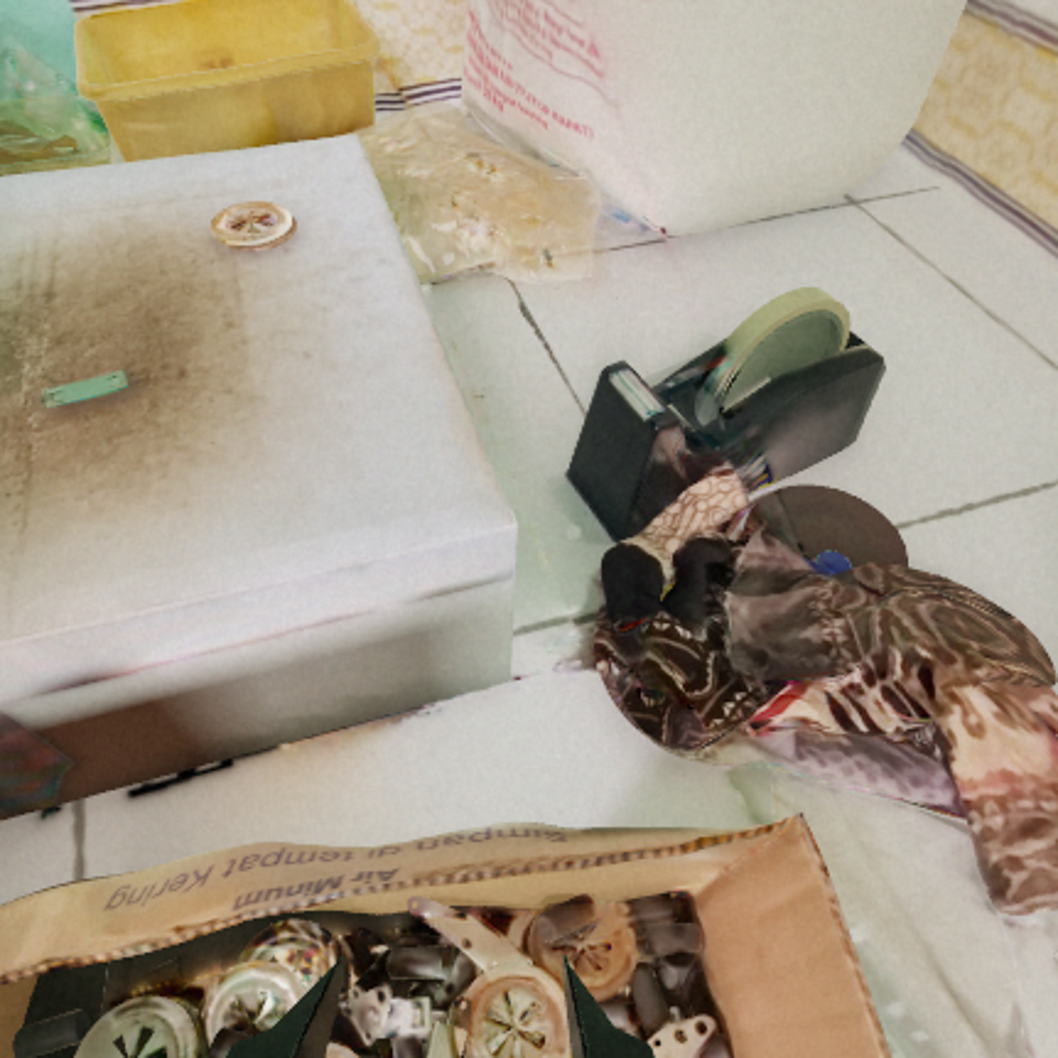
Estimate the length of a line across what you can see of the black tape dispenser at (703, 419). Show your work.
Real size ~ 17.1 cm
Edges: (567, 470), (881, 354)
Size in the image = sqrt((881 - 567)**2 + (470 - 354)**2) = 335 px
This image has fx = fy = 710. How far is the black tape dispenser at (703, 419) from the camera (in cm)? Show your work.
Depth = focal length * real size / size in the image = 710 * 17.1 / 335 = 36.2 cm
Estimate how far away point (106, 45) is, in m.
0.552
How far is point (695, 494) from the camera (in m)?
0.353
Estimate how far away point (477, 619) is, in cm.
27.7
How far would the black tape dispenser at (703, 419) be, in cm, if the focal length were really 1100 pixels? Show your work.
Depth = focal length * real size / size in the image = 1100 * 17.1 / 335 = 56.1 cm
